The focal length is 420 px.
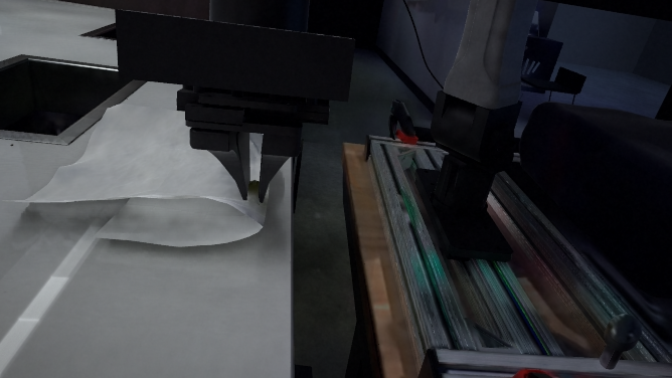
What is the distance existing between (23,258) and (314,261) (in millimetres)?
1465

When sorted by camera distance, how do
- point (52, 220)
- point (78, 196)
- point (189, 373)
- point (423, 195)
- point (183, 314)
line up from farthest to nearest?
1. point (423, 195)
2. point (78, 196)
3. point (52, 220)
4. point (183, 314)
5. point (189, 373)

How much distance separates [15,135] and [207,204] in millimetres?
208

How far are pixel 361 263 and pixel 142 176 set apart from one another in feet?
0.81

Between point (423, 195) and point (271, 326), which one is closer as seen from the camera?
point (271, 326)

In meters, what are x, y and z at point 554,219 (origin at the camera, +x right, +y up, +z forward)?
(0.289, -0.041, 0.556)

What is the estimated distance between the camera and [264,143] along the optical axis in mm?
228

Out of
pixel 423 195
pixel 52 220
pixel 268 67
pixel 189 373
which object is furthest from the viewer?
pixel 423 195

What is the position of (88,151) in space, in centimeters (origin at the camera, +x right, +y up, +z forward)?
(-21.8, 3.3, 37.8)

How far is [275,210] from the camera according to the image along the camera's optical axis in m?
0.35

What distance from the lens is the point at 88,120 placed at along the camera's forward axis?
447mm

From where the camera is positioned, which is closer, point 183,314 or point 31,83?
point 183,314

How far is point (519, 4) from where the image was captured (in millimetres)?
378

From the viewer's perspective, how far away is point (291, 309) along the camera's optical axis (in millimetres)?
253

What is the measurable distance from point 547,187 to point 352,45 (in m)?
0.52

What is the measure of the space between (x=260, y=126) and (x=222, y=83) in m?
0.06

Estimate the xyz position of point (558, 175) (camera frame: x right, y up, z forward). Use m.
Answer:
(0.303, 0.018, 0.571)

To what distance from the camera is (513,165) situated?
2.346ft

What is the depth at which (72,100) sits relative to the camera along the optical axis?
63.9cm

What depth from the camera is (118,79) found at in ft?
2.07

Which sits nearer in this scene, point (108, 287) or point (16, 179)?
point (108, 287)

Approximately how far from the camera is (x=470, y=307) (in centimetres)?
43.4

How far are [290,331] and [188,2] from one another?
3.596ft
